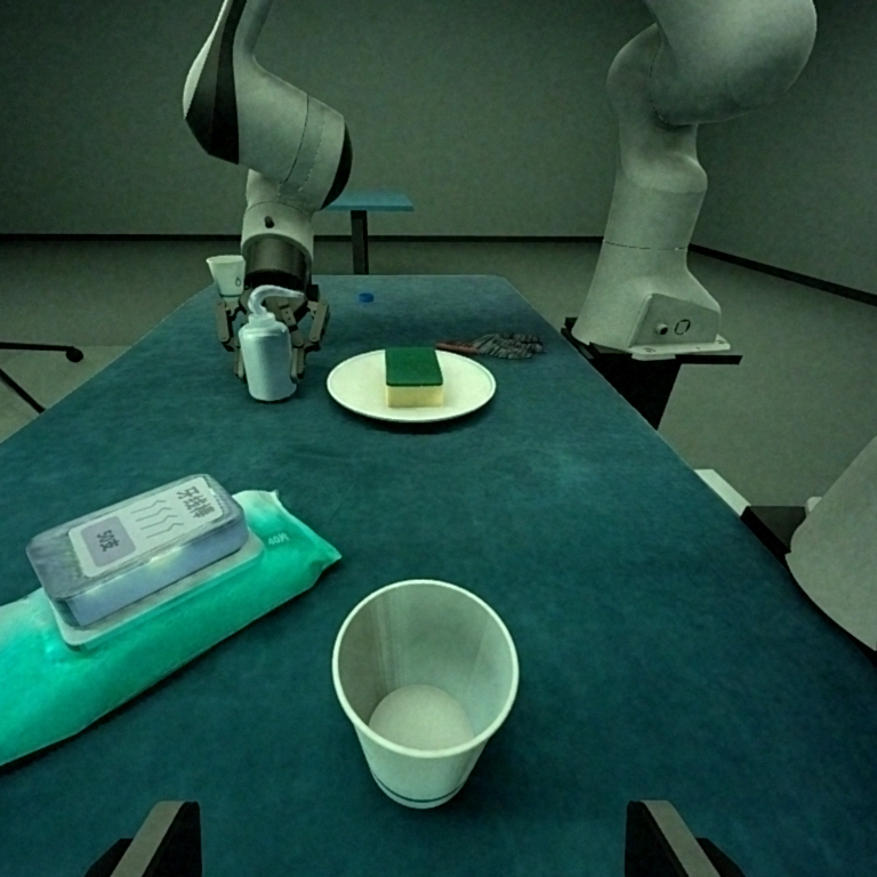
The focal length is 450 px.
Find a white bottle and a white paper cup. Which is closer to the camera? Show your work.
White bottle: pixel (258, 353), depth ≈ 48.6 cm
White paper cup: pixel (409, 692), depth ≈ 23.8 cm
Depths: 23.8 < 48.6
Answer: white paper cup
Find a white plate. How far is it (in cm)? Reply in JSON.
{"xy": [474, 381], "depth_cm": 55.6}
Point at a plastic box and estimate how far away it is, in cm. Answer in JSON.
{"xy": [102, 608], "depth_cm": 22.2}
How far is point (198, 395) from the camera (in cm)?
53.8
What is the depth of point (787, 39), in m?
0.42
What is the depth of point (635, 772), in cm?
21.2
